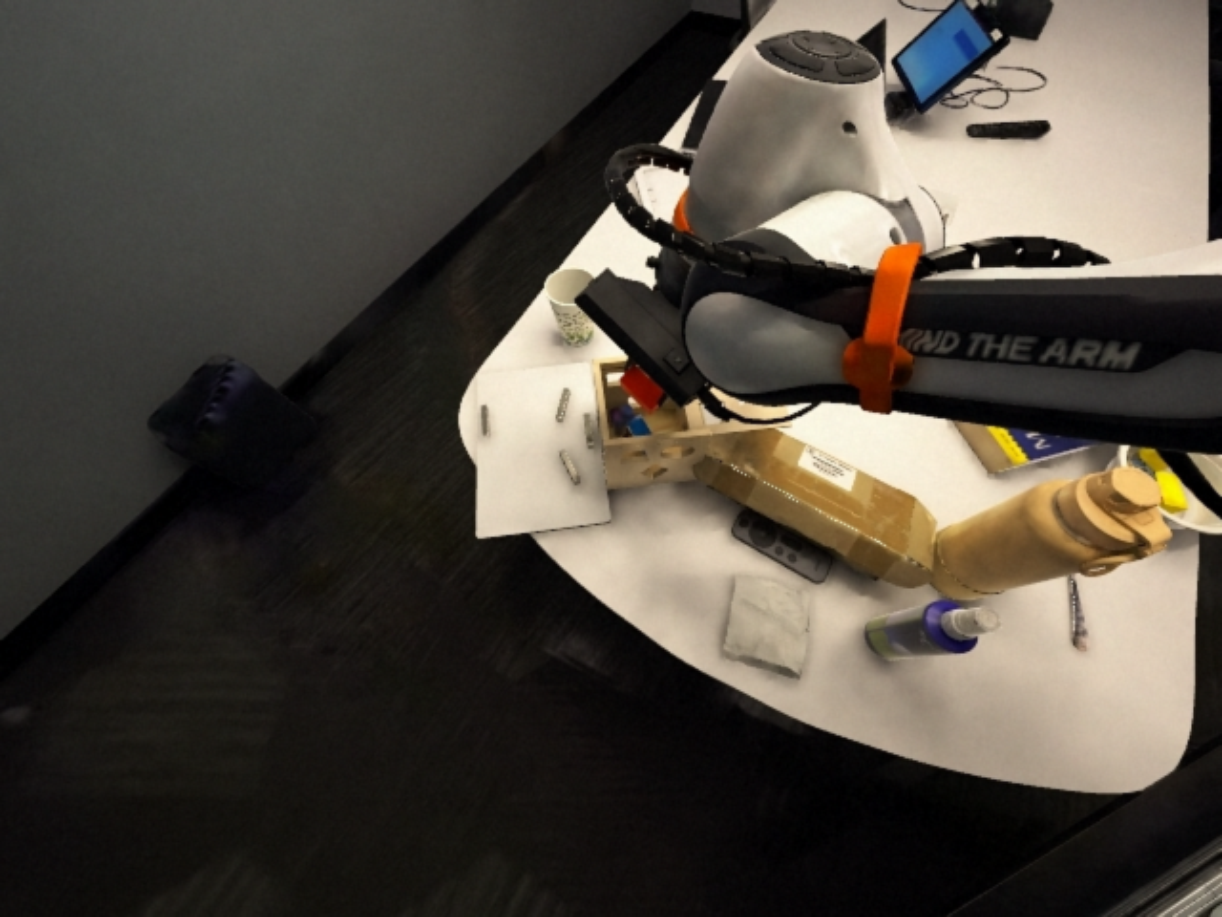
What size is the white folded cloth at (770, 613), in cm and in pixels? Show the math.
Real size ≈ 11.0 cm
Opposite edges: (762, 668), (775, 582)
Size in the image = √((775 - 762)² + (668 - 582)²) = 87 px
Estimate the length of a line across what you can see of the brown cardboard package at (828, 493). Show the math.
Real size ≈ 12.5 cm
Opposite edges: (803, 539), (845, 464)
Size in the image = √((845 - 803)² + (539 - 464)²) = 86 px
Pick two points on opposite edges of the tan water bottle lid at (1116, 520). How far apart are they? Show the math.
Real size ≈ 8.3 cm
Opposite edges: (1101, 472), (1130, 561)
Size in the image = √((1130 - 1101)² + (561 - 472)²) = 94 px
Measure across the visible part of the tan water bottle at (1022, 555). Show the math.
Real size ≈ 9.6 cm
Opposite edges: (1002, 502), (1033, 584)
Size in the image = √((1033 - 1002)² + (584 - 502)²) = 88 px
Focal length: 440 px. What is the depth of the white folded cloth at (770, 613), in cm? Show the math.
Depth = focal length × real size / size in the image = 440 × 11.0 / 87 = 55.6 cm
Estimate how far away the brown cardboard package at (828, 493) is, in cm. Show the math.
Depth = focal length × real size / size in the image = 440 × 12.5 / 86 = 64.0 cm
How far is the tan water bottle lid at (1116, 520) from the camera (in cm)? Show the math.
Depth = focal length × real size / size in the image = 440 × 8.3 / 94 = 38.9 cm
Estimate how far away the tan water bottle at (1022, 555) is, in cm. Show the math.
Depth = focal length × real size / size in the image = 440 × 9.6 / 88 = 48.0 cm
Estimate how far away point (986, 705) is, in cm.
53.3
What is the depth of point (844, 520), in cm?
55.8
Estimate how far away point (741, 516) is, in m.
0.642
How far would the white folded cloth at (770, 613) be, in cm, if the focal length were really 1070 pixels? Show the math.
Depth = focal length × real size / size in the image = 1070 × 11.0 / 87 = 135.3 cm
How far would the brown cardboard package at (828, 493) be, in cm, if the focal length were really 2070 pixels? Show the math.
Depth = focal length × real size / size in the image = 2070 × 12.5 / 86 = 300.9 cm
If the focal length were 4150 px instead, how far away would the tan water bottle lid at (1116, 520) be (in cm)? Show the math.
Depth = focal length × real size / size in the image = 4150 × 8.3 / 94 = 366.4 cm
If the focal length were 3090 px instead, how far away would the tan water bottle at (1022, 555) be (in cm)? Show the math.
Depth = focal length × real size / size in the image = 3090 × 9.6 / 88 = 337.1 cm
